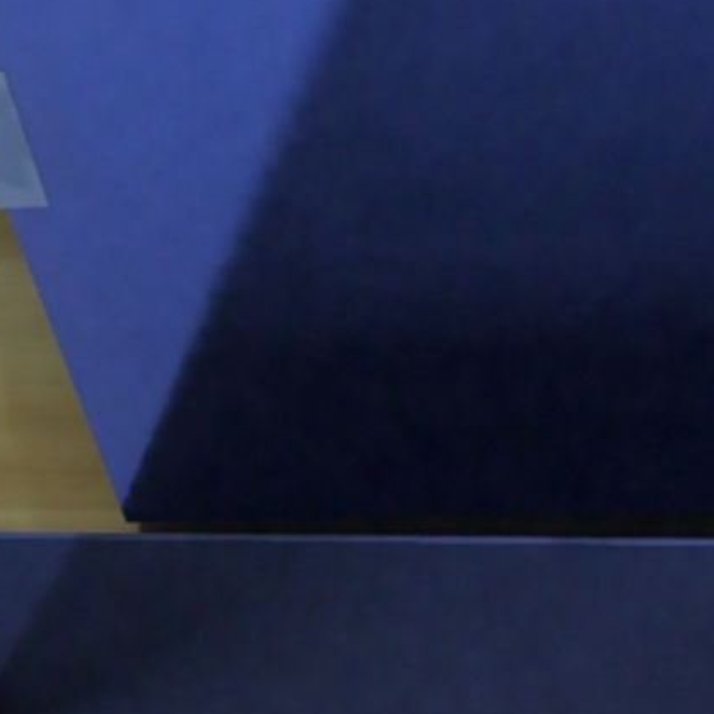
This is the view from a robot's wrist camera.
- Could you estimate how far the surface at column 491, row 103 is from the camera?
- Approximately 23.7 centimetres.
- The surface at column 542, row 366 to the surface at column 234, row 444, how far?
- I get 8.3 centimetres.
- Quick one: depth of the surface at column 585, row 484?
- I'd say 35.8 centimetres.
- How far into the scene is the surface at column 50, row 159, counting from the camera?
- Estimated at 24.6 centimetres.
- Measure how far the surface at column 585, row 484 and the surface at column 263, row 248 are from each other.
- Best guess: 13.3 centimetres.
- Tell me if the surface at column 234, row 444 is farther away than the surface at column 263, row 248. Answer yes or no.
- yes
